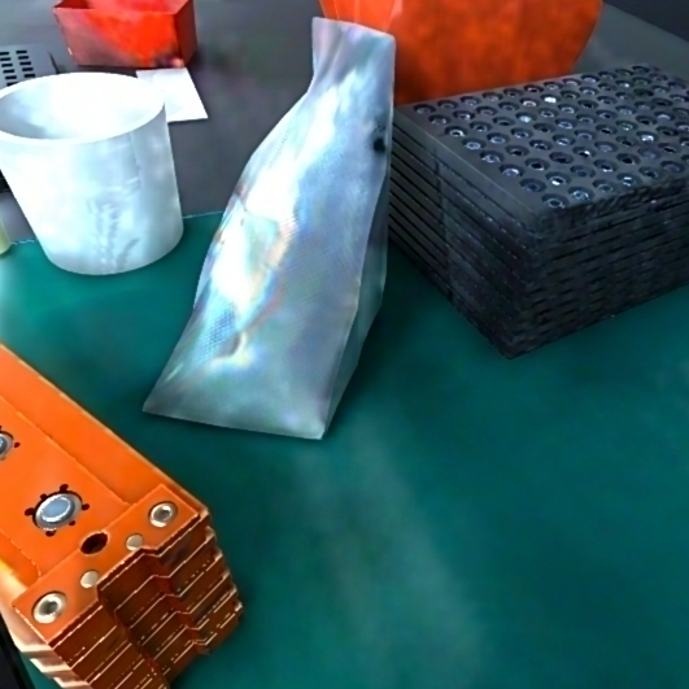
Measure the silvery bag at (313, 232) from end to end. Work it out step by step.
Actual size ≈ 23.7 cm
Edges: (232, 428), (394, 40)
Size in the image = sqrt((394 - 232)^2 + (428 - 40)^2) = 420 px
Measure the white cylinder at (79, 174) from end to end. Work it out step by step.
Actual size ≈ 14.3 cm
Edges: (64, 74), (95, 274)
Size in the image = sqrt((95 - 64)^2 + (274 - 74)^2) = 202 px
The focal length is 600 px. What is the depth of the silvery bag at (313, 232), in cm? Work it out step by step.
Depth = focal length * actual size / size in the image = 600 * 23.7 / 420 = 33.9 cm
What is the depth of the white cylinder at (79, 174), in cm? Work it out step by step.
Depth = focal length * actual size / size in the image = 600 * 14.3 / 202 = 42.5 cm
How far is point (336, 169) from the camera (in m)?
0.36
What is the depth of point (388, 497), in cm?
31.1
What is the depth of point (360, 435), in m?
0.34
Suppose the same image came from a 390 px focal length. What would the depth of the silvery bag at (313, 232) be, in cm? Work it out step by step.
Depth = focal length * actual size / size in the image = 390 * 23.7 / 420 = 22.0 cm
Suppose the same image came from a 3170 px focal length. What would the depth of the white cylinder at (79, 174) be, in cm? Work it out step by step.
Depth = focal length * actual size / size in the image = 3170 * 14.3 / 202 = 224.4 cm
